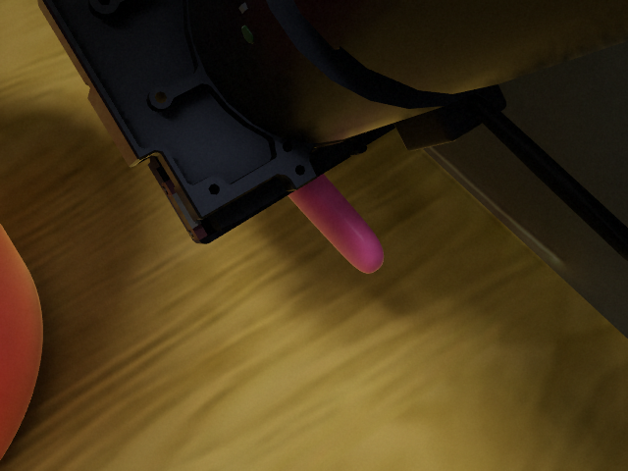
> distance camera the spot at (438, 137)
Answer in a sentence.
The camera sees the spot at (438, 137) at a depth of 128 mm.
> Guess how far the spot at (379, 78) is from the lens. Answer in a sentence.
Measured from the camera, the spot at (379, 78) is 110 mm away.
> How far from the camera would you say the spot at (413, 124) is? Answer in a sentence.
The camera sees the spot at (413, 124) at a depth of 133 mm.
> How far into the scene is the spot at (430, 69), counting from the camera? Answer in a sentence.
The camera sees the spot at (430, 69) at a depth of 91 mm.
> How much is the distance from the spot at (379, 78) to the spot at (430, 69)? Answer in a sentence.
A string stretched from the spot at (379, 78) to the spot at (430, 69) would measure 19 mm.
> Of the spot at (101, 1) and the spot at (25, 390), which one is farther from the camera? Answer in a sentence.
As for the spot at (25, 390) and the spot at (101, 1), the farther away is the spot at (25, 390).
